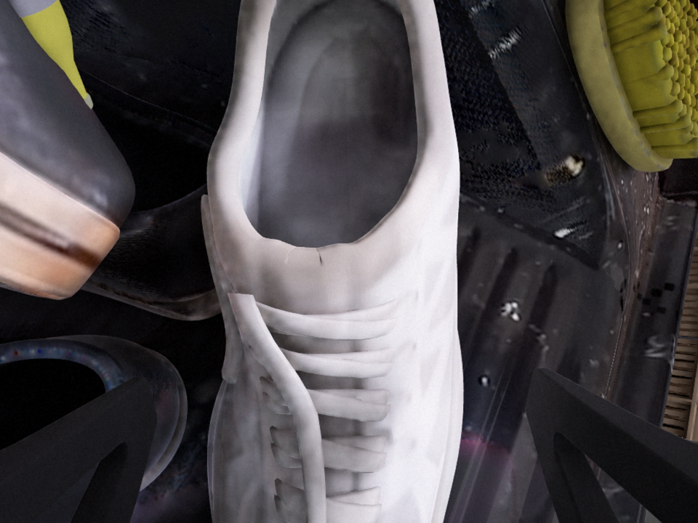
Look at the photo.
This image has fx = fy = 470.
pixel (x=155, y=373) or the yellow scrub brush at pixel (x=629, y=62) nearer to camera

Pixel (x=155, y=373).

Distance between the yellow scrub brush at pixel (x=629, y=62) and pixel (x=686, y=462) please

Around 7.8 inches.

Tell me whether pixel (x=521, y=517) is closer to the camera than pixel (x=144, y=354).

No.

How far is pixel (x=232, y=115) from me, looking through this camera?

Around 5.6 inches.

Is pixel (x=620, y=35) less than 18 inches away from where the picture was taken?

Yes.

